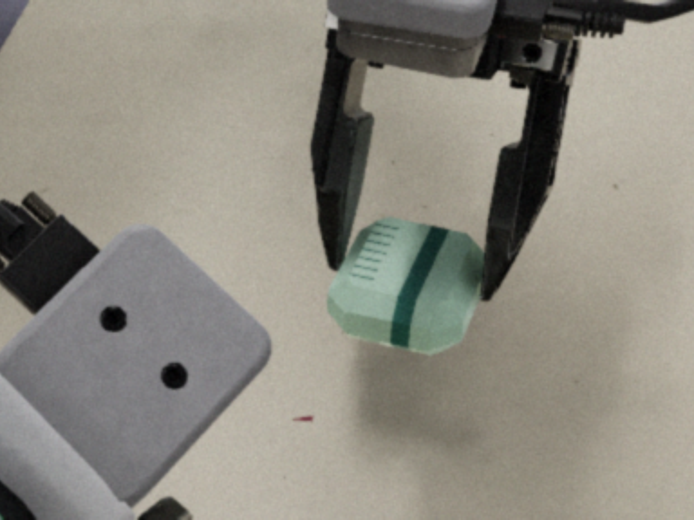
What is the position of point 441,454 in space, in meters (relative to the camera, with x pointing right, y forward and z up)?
(0.032, 0.702, -0.065)

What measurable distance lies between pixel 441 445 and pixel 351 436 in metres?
0.031

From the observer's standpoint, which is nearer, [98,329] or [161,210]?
[98,329]

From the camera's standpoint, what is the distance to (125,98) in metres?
0.854

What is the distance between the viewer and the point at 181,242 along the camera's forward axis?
78.3 centimetres

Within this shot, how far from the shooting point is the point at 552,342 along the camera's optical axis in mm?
750

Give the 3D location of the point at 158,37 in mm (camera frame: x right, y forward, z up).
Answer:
(-80, 890, 95)

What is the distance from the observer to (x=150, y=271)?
1.653 feet

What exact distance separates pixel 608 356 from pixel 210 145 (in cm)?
18.9

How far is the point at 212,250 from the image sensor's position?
0.780 m

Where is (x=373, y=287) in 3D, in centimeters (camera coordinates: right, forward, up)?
(0.8, 67.4, -0.9)

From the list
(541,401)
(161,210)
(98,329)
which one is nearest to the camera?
(98,329)

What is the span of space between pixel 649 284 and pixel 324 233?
151 millimetres

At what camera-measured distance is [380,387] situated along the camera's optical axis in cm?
72.6

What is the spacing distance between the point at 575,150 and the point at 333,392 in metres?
0.178

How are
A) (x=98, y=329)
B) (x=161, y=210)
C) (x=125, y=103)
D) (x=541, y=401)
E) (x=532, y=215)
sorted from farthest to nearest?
(x=125, y=103), (x=161, y=210), (x=541, y=401), (x=532, y=215), (x=98, y=329)

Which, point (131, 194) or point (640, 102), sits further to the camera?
point (640, 102)

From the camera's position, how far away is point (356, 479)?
0.691m

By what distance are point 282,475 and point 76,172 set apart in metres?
0.182

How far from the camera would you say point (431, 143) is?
0.841m

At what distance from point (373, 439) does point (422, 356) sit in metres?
0.047

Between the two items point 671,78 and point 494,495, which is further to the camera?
point 671,78

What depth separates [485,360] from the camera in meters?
0.740
